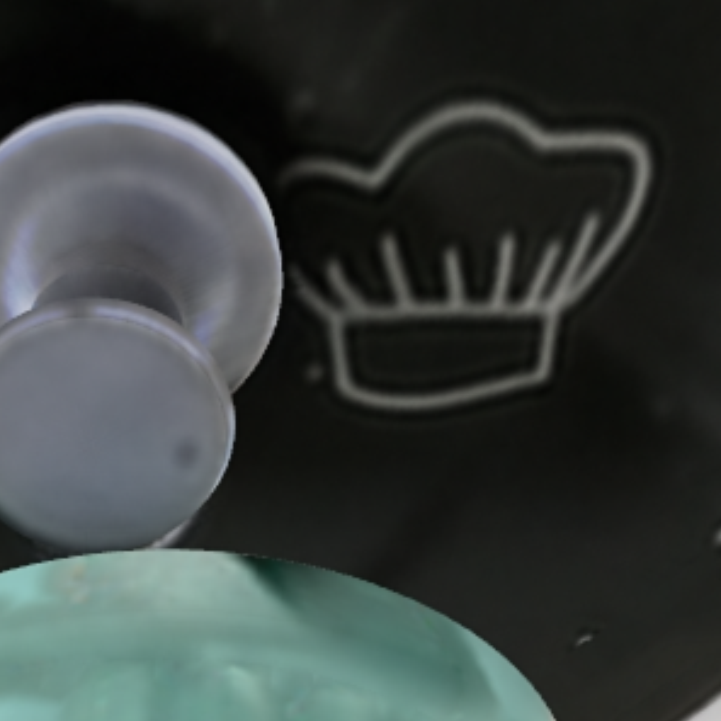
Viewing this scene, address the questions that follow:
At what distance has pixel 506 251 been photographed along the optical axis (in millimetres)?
153

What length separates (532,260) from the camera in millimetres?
154

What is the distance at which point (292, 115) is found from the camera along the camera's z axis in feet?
0.467

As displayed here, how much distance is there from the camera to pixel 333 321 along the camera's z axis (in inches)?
6.11

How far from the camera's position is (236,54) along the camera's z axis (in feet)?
0.454

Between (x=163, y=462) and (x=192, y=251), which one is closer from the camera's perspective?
(x=163, y=462)

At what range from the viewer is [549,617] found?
18.3cm

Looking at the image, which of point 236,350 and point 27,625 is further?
point 236,350

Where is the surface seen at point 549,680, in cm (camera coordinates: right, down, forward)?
(2.7, 4.5, 18.9)

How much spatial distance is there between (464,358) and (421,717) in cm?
7.1

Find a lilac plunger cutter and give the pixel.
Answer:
(100, 350)

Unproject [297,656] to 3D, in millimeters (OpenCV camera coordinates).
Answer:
(-4, 20, 91)

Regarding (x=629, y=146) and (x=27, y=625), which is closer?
(x=27, y=625)

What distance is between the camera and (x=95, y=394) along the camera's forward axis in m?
0.106

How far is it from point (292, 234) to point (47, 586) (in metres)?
0.066

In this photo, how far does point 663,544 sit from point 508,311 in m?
0.043

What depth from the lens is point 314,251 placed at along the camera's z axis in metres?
0.150
